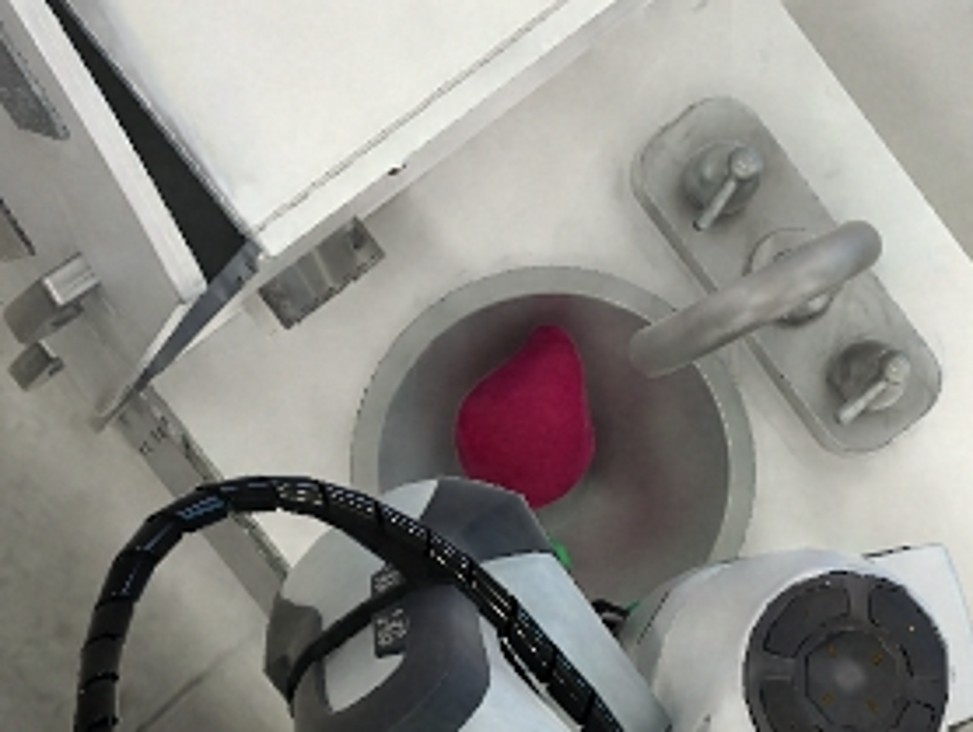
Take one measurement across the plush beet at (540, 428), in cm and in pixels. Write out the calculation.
Real span ≈ 5.8 cm
Opposite edges: (486, 374), (584, 472)
Span in pixels = √((584 − 486)² + (472 − 374)²) = 139 px
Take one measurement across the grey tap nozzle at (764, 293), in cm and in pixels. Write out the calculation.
Real span ≈ 10.5 cm
Opposite edges: (633, 363), (877, 234)
Span in pixels = √((877 − 633)² + (363 − 234)²) = 276 px
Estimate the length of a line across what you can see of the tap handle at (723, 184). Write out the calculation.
Real span ≈ 2.8 cm
Opposite edges: (700, 149), (738, 207)
Span in pixels = √((738 − 700)² + (207 − 149)²) = 69 px
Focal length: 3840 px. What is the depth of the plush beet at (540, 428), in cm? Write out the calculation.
Depth = focal length × real span / span in pixels = 3840 × 5.8 / 139 = 160.2 cm
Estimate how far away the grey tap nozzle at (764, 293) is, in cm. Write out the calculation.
Depth = focal length × real span / span in pixels = 3840 × 10.5 / 276 = 146.1 cm
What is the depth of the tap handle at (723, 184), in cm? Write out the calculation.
Depth = focal length × real span / span in pixels = 3840 × 2.8 / 69 = 155.8 cm
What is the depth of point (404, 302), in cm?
154.5
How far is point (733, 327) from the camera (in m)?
1.410
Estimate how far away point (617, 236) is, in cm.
156.4
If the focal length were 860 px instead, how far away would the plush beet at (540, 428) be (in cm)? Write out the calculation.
Depth = focal length × real span / span in pixels = 860 × 5.8 / 139 = 35.9 cm
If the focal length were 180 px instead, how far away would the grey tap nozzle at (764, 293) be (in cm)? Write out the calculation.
Depth = focal length × real span / span in pixels = 180 × 10.5 / 276 = 6.8 cm
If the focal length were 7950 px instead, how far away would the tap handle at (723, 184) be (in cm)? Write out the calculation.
Depth = focal length × real span / span in pixels = 7950 × 2.8 / 69 = 322.6 cm
